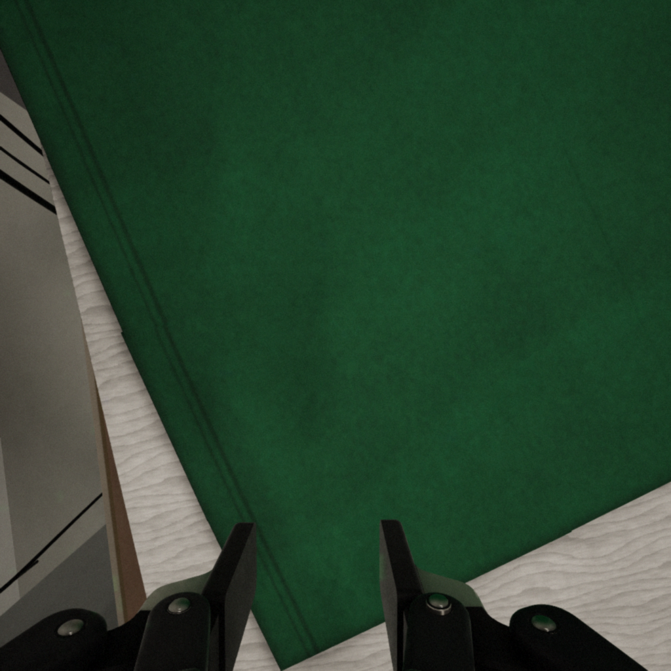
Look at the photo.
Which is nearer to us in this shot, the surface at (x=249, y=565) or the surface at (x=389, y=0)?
the surface at (x=249, y=565)
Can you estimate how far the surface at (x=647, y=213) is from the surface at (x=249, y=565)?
20.7cm
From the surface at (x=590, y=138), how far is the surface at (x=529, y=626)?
18.8cm
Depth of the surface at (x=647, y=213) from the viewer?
18.7cm
